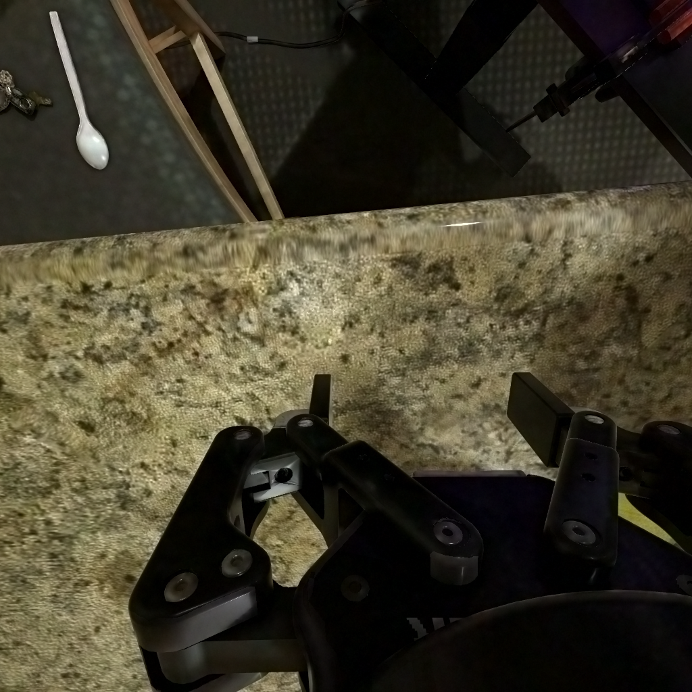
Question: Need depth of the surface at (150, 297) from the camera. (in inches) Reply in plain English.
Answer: The surface at (150, 297) sits 9 inches from the camera.

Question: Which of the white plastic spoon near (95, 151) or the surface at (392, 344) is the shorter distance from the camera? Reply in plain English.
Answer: Out of the white plastic spoon near (95, 151) and the surface at (392, 344), closest to the camera is the surface at (392, 344).

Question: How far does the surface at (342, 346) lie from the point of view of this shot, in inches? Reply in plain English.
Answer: From where the picture was taken, the surface at (342, 346) is about 9 inches away.

